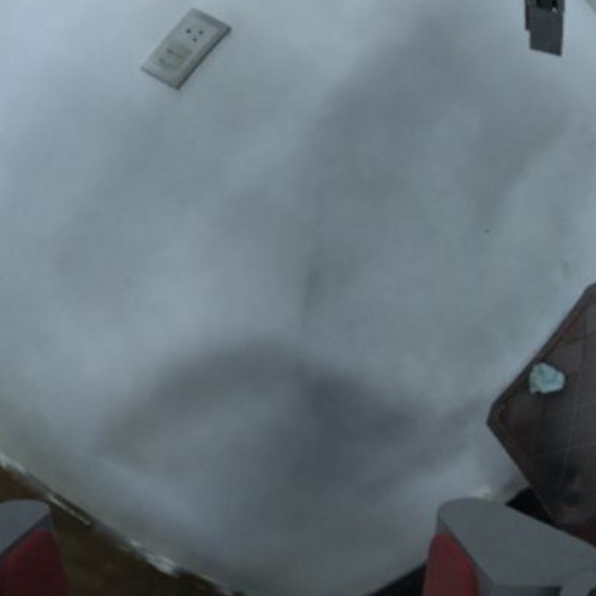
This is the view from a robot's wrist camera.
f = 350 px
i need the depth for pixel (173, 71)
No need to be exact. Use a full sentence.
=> The photo places pixel (173, 71) at a depth of 19 inches.
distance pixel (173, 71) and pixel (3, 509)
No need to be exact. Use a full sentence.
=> The vector from pixel (173, 71) to pixel (3, 509) has a length of 24 inches.
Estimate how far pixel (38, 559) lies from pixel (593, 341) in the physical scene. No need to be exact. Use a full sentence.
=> The direct distance between pixel (593, 341) and pixel (38, 559) works out to 27 inches.
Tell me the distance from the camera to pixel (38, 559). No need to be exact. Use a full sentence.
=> Measured from the camera, pixel (38, 559) is 2 inches away.
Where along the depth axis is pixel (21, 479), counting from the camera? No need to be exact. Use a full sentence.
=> The depth of pixel (21, 479) is 26 inches.
